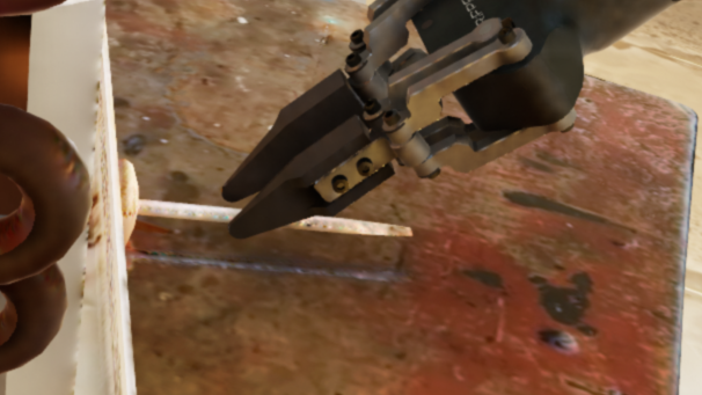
Of the spot at pixel x=16, y=377 and the spot at pixel x=333, y=94, which is a longer way from the camera?
A: the spot at pixel x=333, y=94
B: the spot at pixel x=16, y=377
=> A: the spot at pixel x=333, y=94
Which lies at the greater depth: the spot at pixel x=510, y=137 or the spot at pixel x=56, y=254?
A: the spot at pixel x=56, y=254
B: the spot at pixel x=510, y=137
=> B: the spot at pixel x=510, y=137
Can you estimate how far the spot at pixel x=68, y=381 is from the spot at pixel x=355, y=108?
A: 41.8 cm
B: 9.9 cm
C: 4.9 cm
D: 20.4 cm
=> D: 20.4 cm
In this picture, how far from the camera is the spot at pixel x=24, y=169?
A: 15.8 cm
B: 4.1 cm
C: 2.1 cm
D: 8.0 cm
=> A: 15.8 cm
